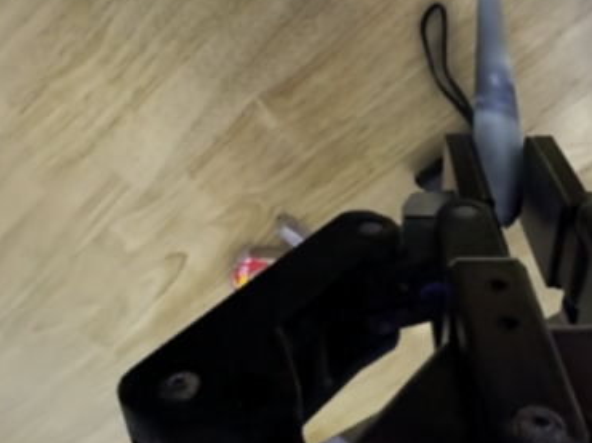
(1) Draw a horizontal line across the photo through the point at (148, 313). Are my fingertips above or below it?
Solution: above
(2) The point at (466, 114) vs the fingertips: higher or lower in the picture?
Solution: higher
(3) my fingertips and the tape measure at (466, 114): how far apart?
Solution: 12.2 in
